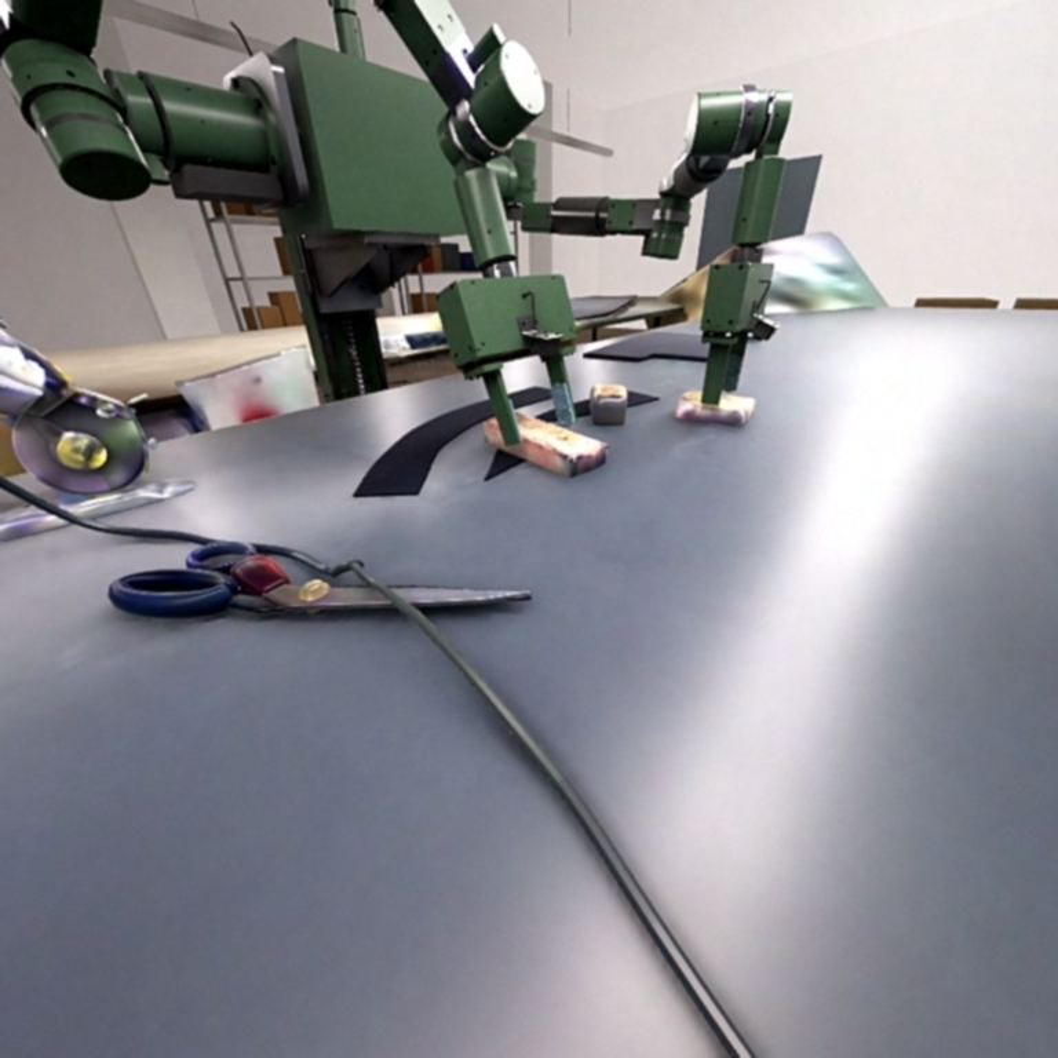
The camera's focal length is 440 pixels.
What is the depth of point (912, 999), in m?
0.133
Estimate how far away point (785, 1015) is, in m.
0.131
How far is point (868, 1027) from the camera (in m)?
0.128
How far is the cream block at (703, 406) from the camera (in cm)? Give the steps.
Physical span ≈ 10.4 cm
Edges: (676, 403), (753, 414)
Span in the image = √((753 − 676)² + (414 − 403)²) = 78 px
Distance = focal length × physical span ÷ span in the image = 440 × 10.4 ÷ 78 = 58.7 cm
